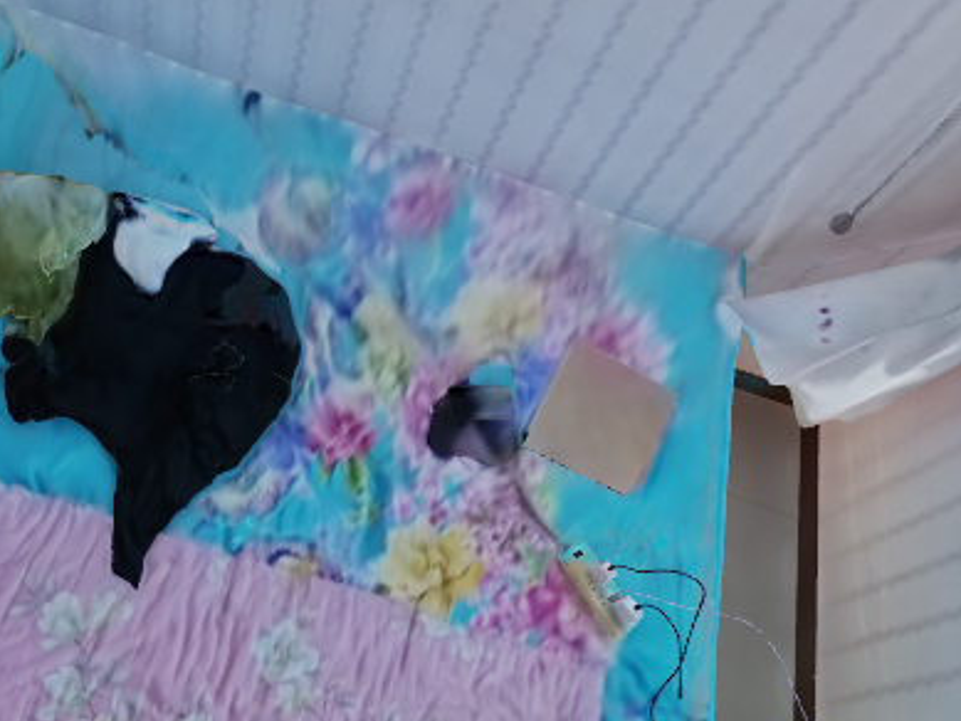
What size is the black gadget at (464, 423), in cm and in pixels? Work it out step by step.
True span ≈ 18.2 cm
Endpoints: (430, 421), (516, 427)
Span in the image = √((516 - 430)² + (427 - 421)²) = 86 px
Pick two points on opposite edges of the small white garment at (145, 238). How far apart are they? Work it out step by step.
True span ≈ 19.0 cm
Endpoints: (116, 258), (189, 210)
Span in the image = √((189 - 116)² + (258 - 210)²) = 87 px
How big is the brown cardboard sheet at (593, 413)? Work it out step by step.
True span ≈ 24.0 cm
Endpoints: (550, 392), (652, 444)
Span in the image = √((652 - 550)² + (444 - 392)²) = 114 px
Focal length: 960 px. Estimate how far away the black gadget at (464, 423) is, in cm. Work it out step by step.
Distance from the camera = focal length · true span / span in the image = 960 · 18.2 / 86 = 203.2 cm
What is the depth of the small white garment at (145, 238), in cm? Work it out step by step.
Distance from the camera = focal length · true span / span in the image = 960 · 19.0 / 87 = 209.7 cm
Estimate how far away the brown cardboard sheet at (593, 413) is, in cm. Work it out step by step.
Distance from the camera = focal length · true span / span in the image = 960 · 24.0 / 114 = 202.1 cm
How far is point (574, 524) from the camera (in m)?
1.909
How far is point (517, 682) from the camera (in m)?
1.736
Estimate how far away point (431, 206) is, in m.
2.206
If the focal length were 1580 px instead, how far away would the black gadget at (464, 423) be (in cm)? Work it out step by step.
Distance from the camera = focal length · true span / span in the image = 1580 · 18.2 / 86 = 334.4 cm
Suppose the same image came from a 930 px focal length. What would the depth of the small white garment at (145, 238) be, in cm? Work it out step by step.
Distance from the camera = focal length · true span / span in the image = 930 · 19.0 / 87 = 203.1 cm
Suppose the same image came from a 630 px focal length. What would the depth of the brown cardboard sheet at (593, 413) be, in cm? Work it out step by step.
Distance from the camera = focal length · true span / span in the image = 630 · 24.0 / 114 = 132.6 cm
